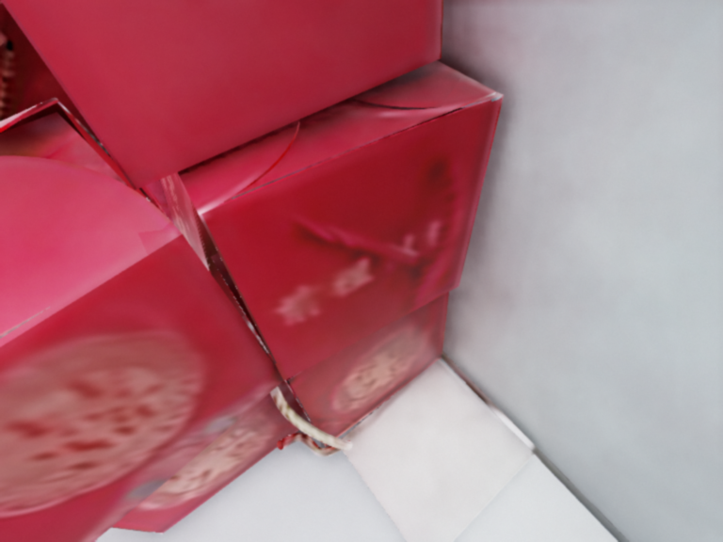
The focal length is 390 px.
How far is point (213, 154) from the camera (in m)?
0.094
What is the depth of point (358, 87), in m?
0.104
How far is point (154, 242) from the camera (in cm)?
8.5
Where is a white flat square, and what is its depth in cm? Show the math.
Pixel: (458, 469)
Endpoints: (381, 505), (483, 403)
Apparent span = sqrt((483 - 381)^2 + (505 - 403)^2) = 144 px
Physical span ≈ 8.2 cm
Distance = focal length * physical span / apparent span = 390 * 8.2 / 144 = 22.2 cm
